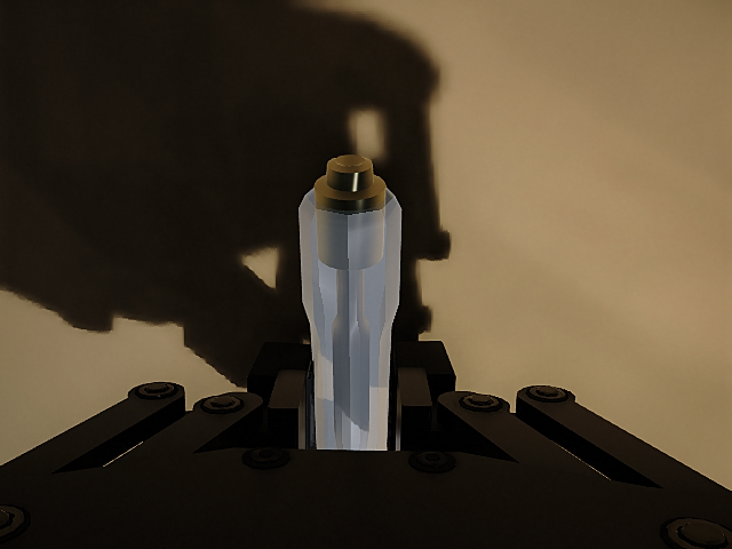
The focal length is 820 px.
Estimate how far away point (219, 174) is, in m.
0.12
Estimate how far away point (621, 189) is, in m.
0.12
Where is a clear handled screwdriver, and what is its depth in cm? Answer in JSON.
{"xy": [337, 272], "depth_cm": 10.9}
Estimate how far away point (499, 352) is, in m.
0.14
